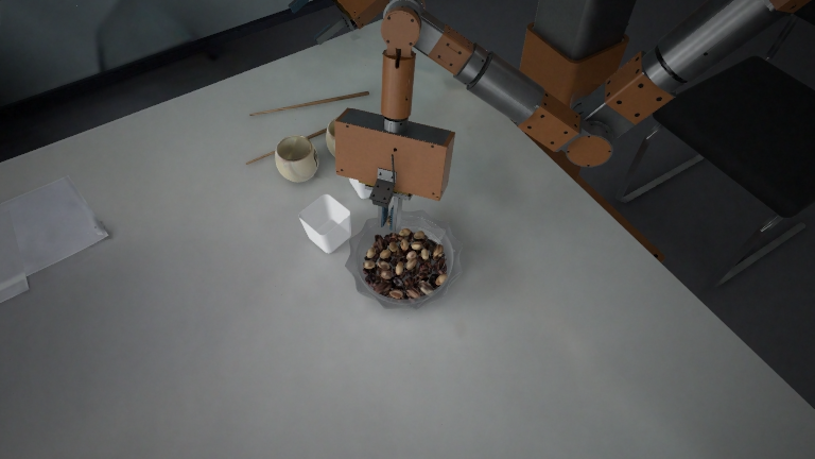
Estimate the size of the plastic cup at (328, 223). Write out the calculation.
Real size ≈ 8.2 cm
Edge pixels: (312, 203), (343, 242)
Size in pixels = √((343 − 312)² + (242 − 203)²) = 50 px
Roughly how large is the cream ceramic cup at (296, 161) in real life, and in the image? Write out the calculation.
Real size ≈ 8.7 cm
Edge pixels: (296, 135), (296, 181)
Size in pixels = 181 − 135 = 46 px
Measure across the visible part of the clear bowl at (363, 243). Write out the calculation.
Real size ≈ 17.2 cm
Edge pixels: (347, 260), (459, 260)
Size in pixels = 459 − 347 = 112 px
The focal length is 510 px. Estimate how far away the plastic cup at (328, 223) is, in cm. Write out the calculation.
Depth = focal length × real size / size in pixels = 510 × 8.2 / 50 = 83.6 cm
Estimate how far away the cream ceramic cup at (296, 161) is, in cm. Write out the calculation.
Depth = focal length × real size / size in pixels = 510 × 8.7 / 46 = 96.5 cm
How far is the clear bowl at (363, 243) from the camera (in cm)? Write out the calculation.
Depth = focal length × real size / size in pixels = 510 × 17.2 / 112 = 78.3 cm
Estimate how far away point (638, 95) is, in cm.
65.7
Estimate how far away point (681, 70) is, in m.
0.607
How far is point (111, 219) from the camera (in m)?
0.912
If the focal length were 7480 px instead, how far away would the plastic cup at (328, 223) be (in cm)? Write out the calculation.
Depth = focal length × real size / size in pixels = 7480 × 8.2 / 50 = 1226.7 cm
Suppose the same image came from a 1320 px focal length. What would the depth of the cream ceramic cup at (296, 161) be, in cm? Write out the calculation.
Depth = focal length × real size / size in pixels = 1320 × 8.7 / 46 = 249.7 cm
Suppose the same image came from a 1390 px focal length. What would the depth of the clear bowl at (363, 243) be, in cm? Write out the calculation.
Depth = focal length × real size / size in pixels = 1390 × 17.2 / 112 = 213.5 cm
